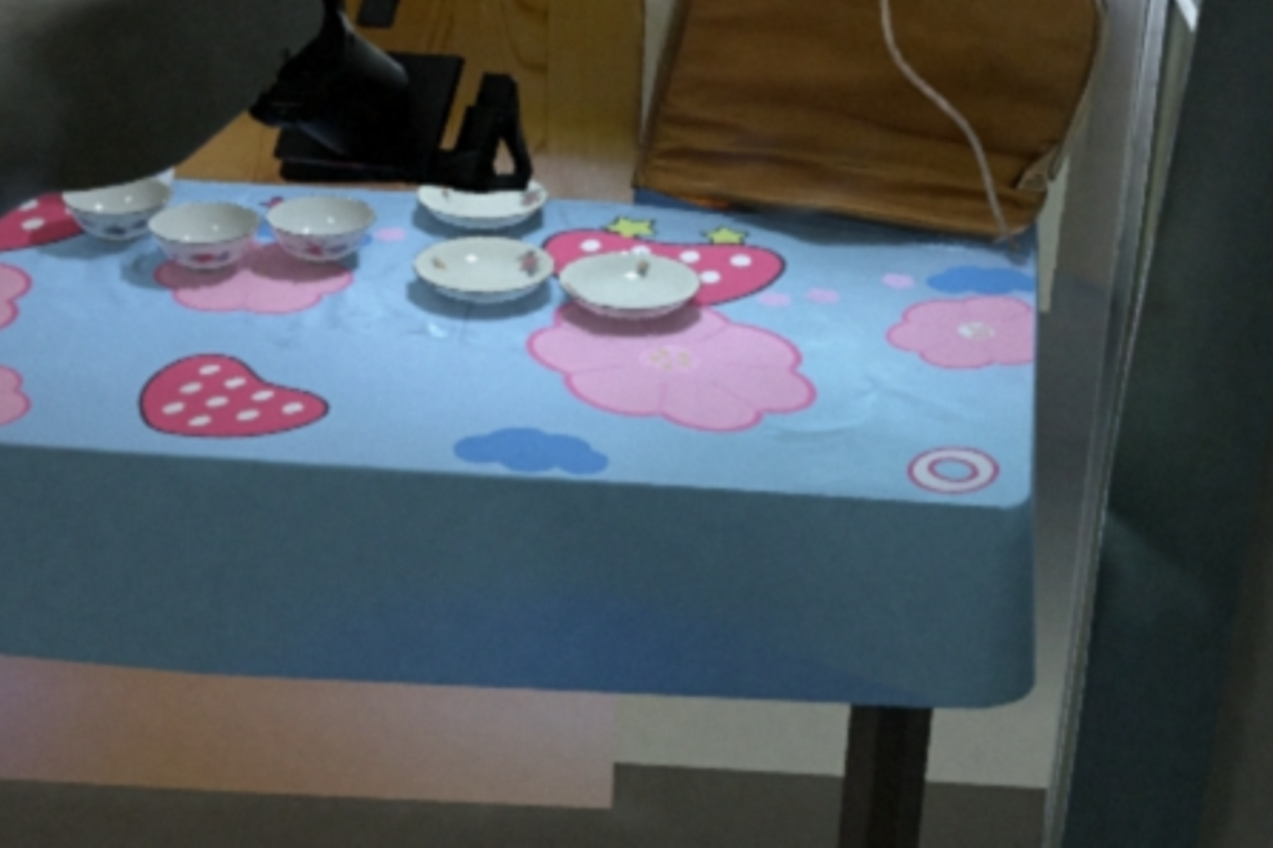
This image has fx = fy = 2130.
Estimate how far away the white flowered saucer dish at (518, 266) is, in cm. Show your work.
Real size ≈ 11.2 cm
Edge pixels: (414, 269), (553, 269)
Size in the image = 553 − 414 = 139 px
Depth = focal length × real size / size in the image = 2130 × 11.2 / 139 = 171.6 cm
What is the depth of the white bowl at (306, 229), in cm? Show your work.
Real size ≈ 7.7 cm
Edge pixels: (271, 229), (368, 229)
Size in the image = 368 − 271 = 97 px
Depth = focal length × real size / size in the image = 2130 × 7.7 / 97 = 169.1 cm
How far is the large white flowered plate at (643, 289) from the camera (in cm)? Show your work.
Real size ≈ 11.4 cm
Edge pixels: (559, 285), (701, 285)
Size in the image = 701 − 559 = 142 px
Depth = focal length × real size / size in the image = 2130 × 11.4 / 142 = 171.0 cm
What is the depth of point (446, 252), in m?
1.758
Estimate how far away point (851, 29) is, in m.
1.930
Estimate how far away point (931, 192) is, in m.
1.914
